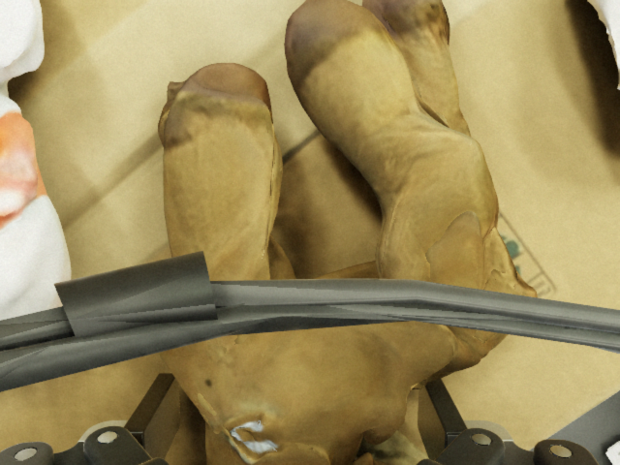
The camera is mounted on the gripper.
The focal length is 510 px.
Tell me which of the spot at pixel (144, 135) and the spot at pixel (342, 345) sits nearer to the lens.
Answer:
The spot at pixel (342, 345)
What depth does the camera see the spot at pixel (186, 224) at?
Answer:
14.0 cm
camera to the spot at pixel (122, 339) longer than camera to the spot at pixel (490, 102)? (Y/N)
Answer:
N
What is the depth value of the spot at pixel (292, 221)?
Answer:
17.9 cm
